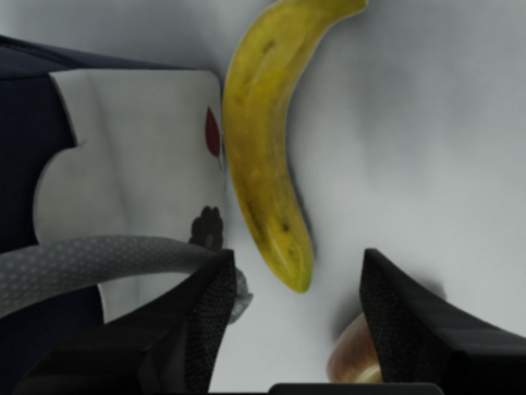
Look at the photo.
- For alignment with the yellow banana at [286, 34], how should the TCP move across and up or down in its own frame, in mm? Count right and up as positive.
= (-5, 99)
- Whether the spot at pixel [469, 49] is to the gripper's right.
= Yes
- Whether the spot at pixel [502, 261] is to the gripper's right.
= Yes
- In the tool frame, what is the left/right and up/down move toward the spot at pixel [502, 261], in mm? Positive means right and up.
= (133, -27)
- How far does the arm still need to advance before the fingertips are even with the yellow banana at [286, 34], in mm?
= 53
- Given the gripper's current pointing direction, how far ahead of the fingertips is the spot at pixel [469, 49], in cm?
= 5.9
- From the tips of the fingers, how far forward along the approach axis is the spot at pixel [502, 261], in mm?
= 44
